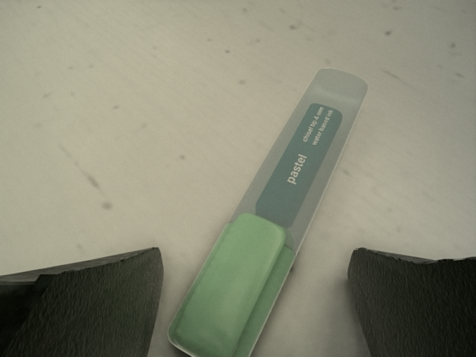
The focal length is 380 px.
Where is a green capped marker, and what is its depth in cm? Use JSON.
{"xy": [315, 156], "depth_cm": 13.3}
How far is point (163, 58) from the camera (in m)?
0.193
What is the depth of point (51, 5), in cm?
22.6
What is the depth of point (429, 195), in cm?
14.0
